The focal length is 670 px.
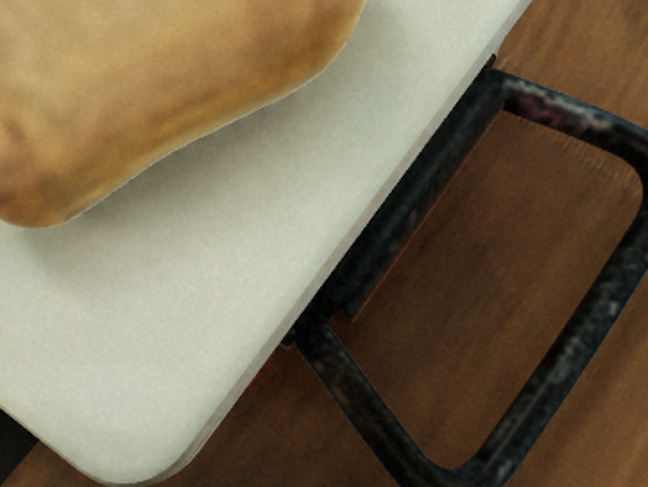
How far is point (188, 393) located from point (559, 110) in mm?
117

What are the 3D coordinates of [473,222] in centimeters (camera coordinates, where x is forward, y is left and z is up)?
(19.3, -4.2, 0.6)

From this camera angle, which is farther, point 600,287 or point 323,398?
point 323,398

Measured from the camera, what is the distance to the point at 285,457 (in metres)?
0.173

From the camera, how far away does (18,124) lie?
0.221 feet

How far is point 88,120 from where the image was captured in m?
0.068

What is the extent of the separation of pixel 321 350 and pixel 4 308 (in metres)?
0.071

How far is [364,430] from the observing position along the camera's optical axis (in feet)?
0.450

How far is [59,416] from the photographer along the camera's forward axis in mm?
77

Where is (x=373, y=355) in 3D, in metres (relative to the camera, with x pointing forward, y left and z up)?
(0.181, -0.013, -0.030)

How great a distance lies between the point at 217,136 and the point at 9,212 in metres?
0.028

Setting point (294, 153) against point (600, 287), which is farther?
point (600, 287)

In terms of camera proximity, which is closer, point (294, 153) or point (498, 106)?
point (294, 153)

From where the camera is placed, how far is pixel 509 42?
21.0 centimetres

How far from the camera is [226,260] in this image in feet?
0.272

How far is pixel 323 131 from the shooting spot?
88 mm

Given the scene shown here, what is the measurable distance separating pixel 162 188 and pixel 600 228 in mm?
148
